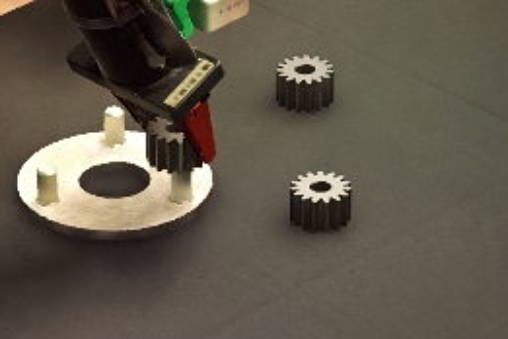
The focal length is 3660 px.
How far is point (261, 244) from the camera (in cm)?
251.1
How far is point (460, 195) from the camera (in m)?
2.560
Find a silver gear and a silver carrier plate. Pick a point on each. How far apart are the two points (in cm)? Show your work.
Silver gear: at (180, 158), depth ~ 250.6 cm
Silver carrier plate: at (76, 209), depth ~ 254.0 cm
Gap in the image plane ~ 7.9 cm
Depth gap = 254.0 - 250.6 = 3.4 cm
Straight-line distance = sqrt(gap in the image plane**2 + depth gap**2) = sqrt(7.9**2 + 3.4**2) = 8.6 cm
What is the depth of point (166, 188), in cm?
256.2
